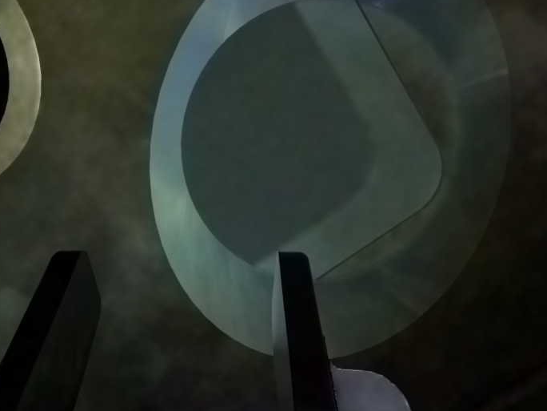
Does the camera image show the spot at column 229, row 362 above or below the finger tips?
In the camera image, the spot at column 229, row 362 is below the finger tips.

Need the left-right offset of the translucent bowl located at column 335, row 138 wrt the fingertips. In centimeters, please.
5.5 centimetres to the right, roughly.

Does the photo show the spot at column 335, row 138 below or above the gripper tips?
The spot at column 335, row 138 appears above the gripper tips in the photo.

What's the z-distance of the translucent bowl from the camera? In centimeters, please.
Estimated at 16.6 centimetres.

